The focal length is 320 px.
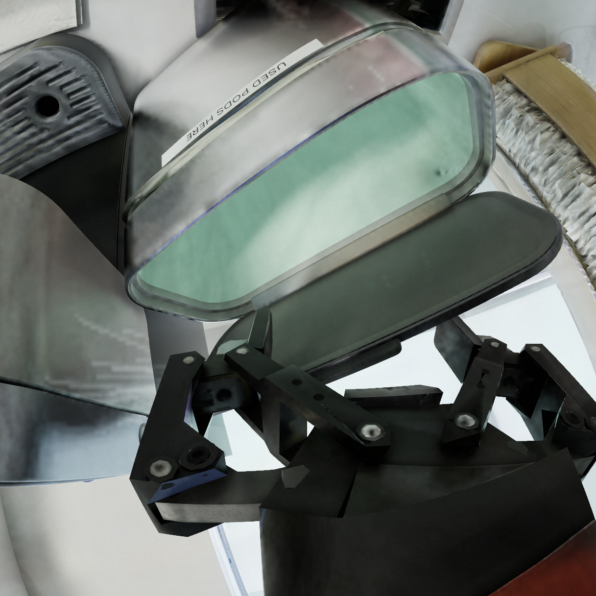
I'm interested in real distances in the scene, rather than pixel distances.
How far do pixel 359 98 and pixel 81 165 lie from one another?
25.5 cm

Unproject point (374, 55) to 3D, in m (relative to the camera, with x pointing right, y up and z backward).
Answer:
(0.035, 0.109, -0.115)

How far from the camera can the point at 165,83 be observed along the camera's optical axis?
0.723ft

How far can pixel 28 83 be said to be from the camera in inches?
6.30

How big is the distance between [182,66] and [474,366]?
29.3cm

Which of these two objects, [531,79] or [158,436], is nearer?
[158,436]

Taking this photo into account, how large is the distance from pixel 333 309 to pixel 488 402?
0.360 ft

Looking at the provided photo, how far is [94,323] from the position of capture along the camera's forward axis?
0.140 metres

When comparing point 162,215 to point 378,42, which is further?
point 162,215

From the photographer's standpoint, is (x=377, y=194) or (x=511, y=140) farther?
(x=511, y=140)

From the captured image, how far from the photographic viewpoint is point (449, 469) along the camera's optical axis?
6.4cm

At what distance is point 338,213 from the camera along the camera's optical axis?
23.3 cm

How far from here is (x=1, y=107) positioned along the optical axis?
0.530ft

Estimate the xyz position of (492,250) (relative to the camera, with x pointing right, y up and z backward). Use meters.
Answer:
(0.089, 0.021, -0.129)

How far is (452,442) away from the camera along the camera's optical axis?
7.0 centimetres

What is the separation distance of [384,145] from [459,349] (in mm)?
166

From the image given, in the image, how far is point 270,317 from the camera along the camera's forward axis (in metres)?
0.145
